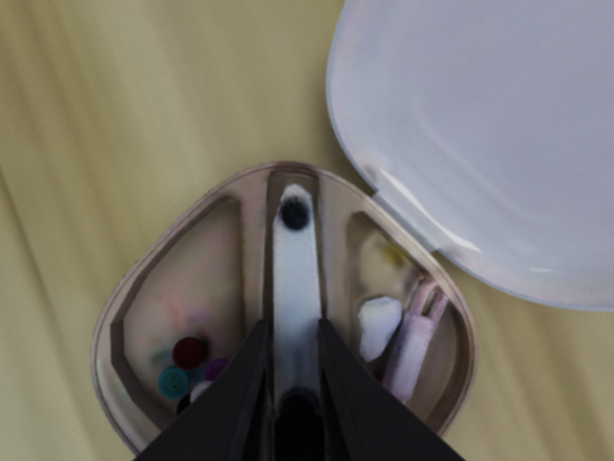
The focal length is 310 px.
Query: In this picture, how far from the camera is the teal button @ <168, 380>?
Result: 0.11 meters
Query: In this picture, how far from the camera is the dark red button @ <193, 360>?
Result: 0.11 meters
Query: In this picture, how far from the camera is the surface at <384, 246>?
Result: 0.12 meters
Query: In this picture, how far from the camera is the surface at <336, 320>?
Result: 0.11 meters
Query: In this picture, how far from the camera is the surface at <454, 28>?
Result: 0.08 meters
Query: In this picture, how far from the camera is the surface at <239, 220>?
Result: 0.11 meters
